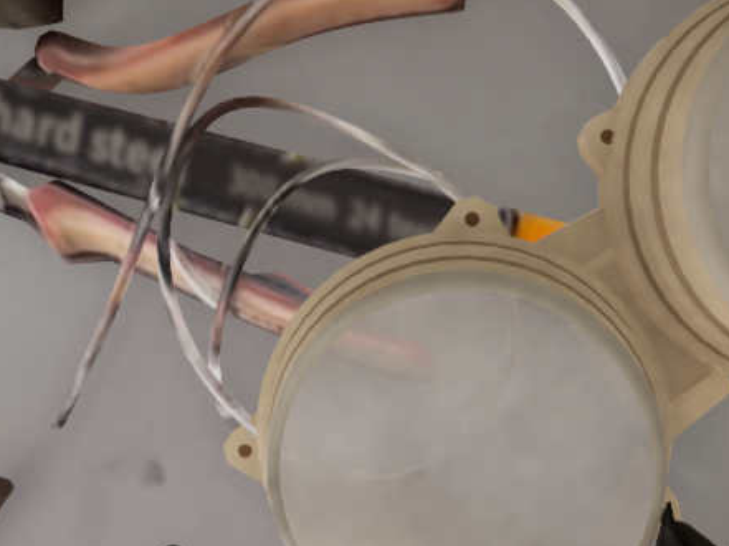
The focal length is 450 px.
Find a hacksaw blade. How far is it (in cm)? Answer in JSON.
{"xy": [123, 158], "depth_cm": 12.0}
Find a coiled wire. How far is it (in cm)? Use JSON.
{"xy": [159, 186], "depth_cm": 11.3}
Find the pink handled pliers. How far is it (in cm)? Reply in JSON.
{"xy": [98, 225], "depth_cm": 11.9}
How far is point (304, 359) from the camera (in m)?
0.088
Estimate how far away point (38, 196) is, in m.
0.120
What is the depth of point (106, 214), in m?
0.117
